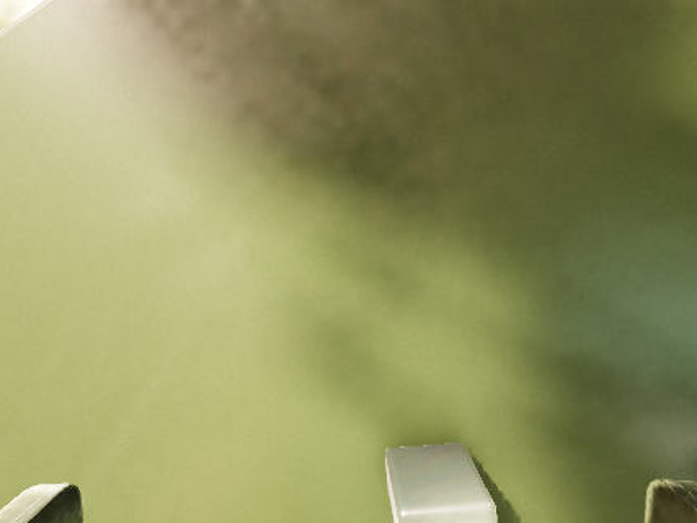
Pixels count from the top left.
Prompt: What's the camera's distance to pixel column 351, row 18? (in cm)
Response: Pixel column 351, row 18 sits about 17.5cm away.

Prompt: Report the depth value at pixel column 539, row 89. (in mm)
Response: Roughly 182mm.

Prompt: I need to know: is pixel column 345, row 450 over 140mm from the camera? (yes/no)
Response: yes

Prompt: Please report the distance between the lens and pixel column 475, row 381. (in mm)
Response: It's about 207mm away.

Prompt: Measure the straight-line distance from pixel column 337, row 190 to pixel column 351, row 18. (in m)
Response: That's roughly 0.067m.

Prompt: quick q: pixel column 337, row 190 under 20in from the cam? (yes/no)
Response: yes

